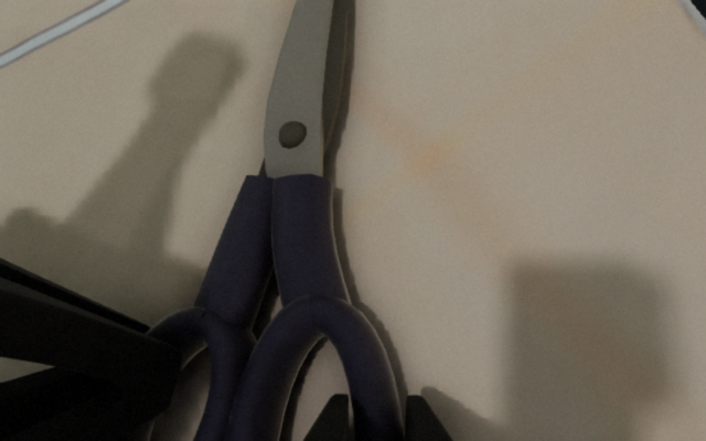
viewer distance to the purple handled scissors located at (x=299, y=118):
141 mm
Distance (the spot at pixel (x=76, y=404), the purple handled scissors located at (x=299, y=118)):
88 mm
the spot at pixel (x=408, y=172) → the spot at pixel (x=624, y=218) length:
51 mm
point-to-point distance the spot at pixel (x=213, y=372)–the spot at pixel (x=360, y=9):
114 mm
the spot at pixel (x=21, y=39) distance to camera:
217 mm
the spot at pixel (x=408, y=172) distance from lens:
137 mm
